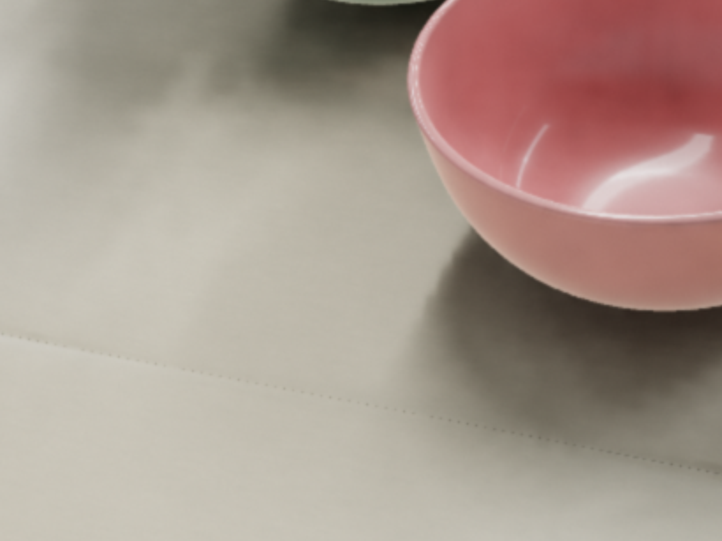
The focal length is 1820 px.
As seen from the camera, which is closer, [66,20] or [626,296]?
[626,296]

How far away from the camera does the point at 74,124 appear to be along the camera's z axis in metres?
0.577

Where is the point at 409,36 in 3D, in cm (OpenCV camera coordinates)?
(1.6, -7.6, 59.2)

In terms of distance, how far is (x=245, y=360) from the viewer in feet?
1.596

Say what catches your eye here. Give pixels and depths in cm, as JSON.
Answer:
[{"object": "pink bowl", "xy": [543, 90], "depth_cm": 52.8}]

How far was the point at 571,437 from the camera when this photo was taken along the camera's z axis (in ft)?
1.483

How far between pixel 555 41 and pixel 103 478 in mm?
183

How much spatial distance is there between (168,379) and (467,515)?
0.095 metres

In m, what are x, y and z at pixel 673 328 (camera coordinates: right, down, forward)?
(0.082, 0.015, 0.476)

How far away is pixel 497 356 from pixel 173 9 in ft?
0.683

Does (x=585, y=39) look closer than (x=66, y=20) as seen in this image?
Yes

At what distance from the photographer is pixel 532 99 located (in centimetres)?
52.6

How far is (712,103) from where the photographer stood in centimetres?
52.7

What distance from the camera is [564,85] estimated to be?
0.530 metres

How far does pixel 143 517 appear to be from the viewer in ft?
1.473

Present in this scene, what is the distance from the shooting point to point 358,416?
46.6 cm

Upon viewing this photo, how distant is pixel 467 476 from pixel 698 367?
68mm

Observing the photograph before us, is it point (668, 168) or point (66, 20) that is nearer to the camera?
point (668, 168)
